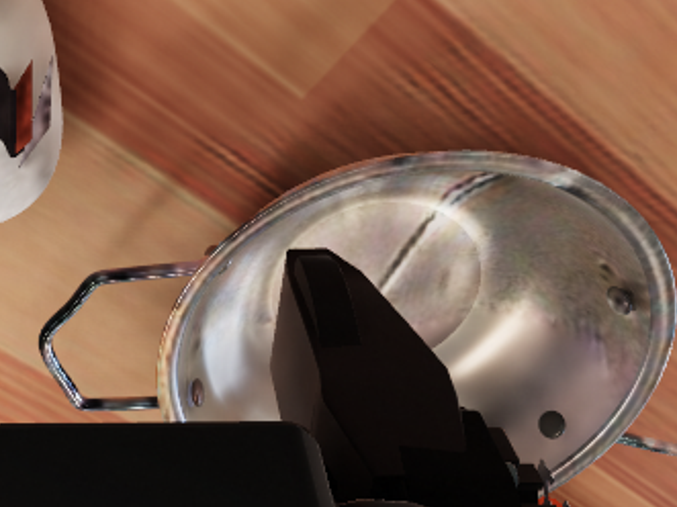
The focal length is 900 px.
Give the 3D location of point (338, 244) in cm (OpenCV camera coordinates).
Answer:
(-0.1, -0.2, 20.4)

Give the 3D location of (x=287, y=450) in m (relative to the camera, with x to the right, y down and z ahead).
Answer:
(-0.004, 0.015, 0.072)

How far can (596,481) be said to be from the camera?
269mm

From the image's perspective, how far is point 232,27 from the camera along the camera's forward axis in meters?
0.172

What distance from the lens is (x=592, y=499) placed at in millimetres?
273

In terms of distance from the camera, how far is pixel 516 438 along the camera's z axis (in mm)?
223

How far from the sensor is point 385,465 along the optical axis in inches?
4.16

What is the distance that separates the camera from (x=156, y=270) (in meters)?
0.166

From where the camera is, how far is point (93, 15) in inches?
6.43

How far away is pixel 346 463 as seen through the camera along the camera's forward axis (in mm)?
110

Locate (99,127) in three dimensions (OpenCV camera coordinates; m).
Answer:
(-0.048, -0.026, 0.176)

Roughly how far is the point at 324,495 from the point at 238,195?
0.422ft

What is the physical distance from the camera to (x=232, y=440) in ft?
0.234
